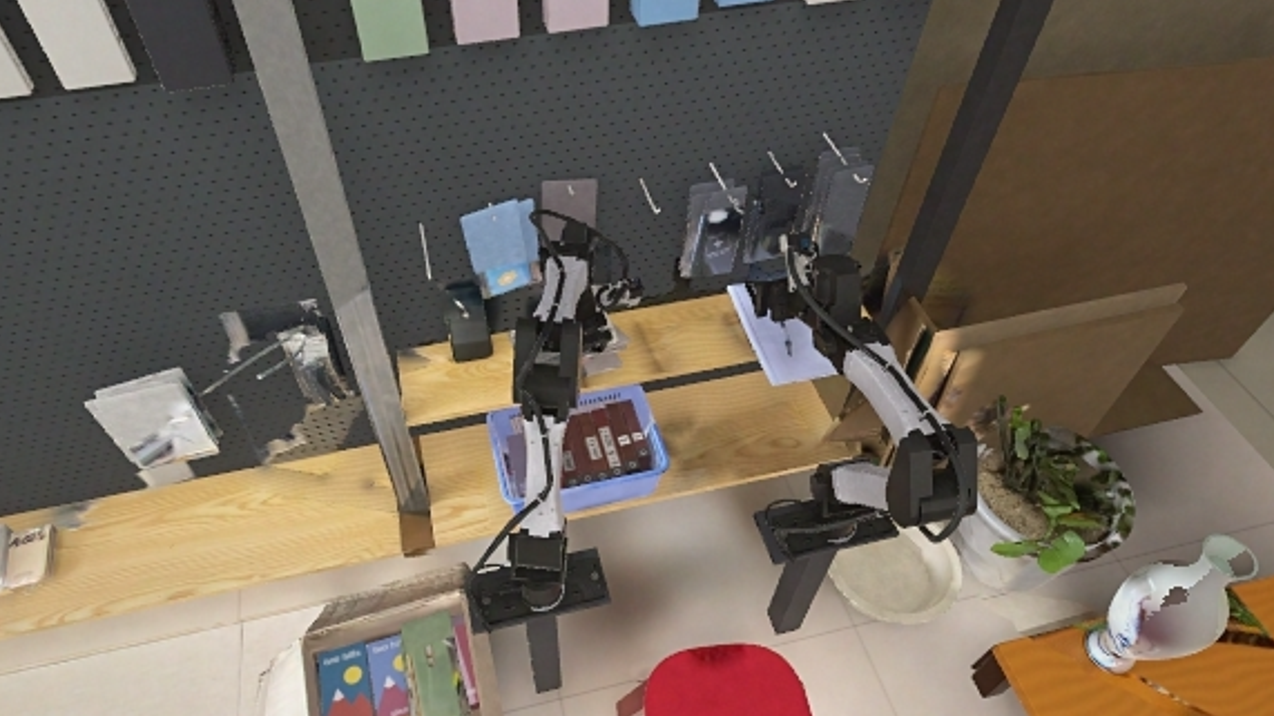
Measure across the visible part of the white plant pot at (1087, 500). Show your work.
True span ≈ 36.1 cm
Opposite edges: (1001, 589), (1079, 435)
Span in pixels = √((1079 − 1001)² + (589 − 435)²) = 173 px
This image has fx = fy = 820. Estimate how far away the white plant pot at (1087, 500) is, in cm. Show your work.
Distance from the camera = focal length × true span ÷ span in pixels = 820 × 36.1 ÷ 173 = 171.1 cm
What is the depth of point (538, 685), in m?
1.576
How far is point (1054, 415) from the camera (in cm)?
169.6
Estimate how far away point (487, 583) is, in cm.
131.7
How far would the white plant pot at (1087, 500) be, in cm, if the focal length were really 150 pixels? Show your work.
Distance from the camera = focal length × true span ÷ span in pixels = 150 × 36.1 ÷ 173 = 31.3 cm
